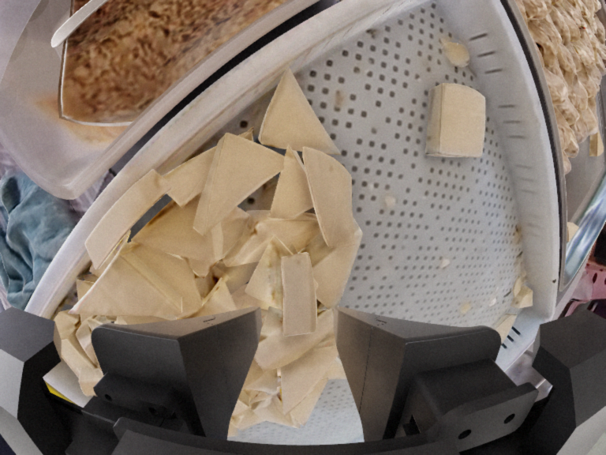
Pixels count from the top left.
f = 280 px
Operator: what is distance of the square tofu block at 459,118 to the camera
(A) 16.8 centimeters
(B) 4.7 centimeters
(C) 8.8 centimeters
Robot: A
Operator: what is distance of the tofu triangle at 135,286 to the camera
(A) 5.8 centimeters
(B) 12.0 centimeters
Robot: B
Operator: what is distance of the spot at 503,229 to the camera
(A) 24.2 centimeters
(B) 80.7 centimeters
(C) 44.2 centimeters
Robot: A
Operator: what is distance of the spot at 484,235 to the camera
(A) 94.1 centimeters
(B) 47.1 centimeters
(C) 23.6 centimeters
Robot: C
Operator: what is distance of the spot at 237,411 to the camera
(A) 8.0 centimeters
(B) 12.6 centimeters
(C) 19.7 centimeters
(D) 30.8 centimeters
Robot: C
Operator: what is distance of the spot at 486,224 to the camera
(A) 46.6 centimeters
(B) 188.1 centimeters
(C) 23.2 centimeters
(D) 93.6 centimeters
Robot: C
